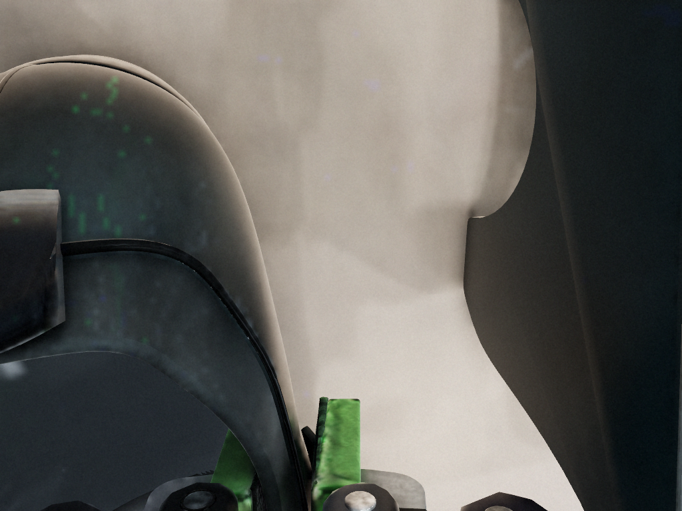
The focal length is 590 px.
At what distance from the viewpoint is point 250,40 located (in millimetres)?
160

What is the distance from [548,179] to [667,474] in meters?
0.073

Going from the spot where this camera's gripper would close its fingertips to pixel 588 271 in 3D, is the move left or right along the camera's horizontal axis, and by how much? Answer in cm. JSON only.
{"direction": "right", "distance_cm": 6.9}

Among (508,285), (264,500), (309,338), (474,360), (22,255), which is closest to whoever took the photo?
(22,255)

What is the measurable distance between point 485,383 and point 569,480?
7.5cm

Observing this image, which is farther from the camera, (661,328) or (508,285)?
(508,285)

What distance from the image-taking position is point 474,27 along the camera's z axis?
173mm

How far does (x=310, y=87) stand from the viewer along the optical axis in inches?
6.67

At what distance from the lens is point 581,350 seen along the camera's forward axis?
14.6 centimetres

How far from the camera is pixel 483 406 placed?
0.783ft

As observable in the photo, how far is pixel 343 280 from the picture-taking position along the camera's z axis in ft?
0.653

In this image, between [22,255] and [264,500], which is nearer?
[22,255]

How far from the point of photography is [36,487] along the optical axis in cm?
13.8

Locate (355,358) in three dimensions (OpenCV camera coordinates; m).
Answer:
(0.005, 0.038, 0.214)

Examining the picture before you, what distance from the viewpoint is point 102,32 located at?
152mm

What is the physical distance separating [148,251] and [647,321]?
0.101 meters

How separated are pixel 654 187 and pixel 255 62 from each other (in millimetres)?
106

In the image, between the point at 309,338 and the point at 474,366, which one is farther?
the point at 474,366

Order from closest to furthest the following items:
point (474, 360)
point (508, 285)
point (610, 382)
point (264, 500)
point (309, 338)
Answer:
point (264, 500), point (610, 382), point (508, 285), point (309, 338), point (474, 360)

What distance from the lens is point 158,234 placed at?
8.1cm

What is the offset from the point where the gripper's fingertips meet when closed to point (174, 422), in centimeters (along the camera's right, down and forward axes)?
(-3.4, 0.1, 2.0)

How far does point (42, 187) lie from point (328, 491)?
6.5 cm

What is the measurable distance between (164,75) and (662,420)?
5.79 inches

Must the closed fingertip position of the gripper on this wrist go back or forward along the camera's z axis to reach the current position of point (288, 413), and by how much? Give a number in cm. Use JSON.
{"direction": "back", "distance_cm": 2.7}

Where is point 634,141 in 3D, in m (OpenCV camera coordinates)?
(0.060, -0.023, 0.119)

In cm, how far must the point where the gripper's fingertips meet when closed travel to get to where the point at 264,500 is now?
2.7

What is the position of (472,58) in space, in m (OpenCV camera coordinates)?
(0.040, -0.060, 0.176)
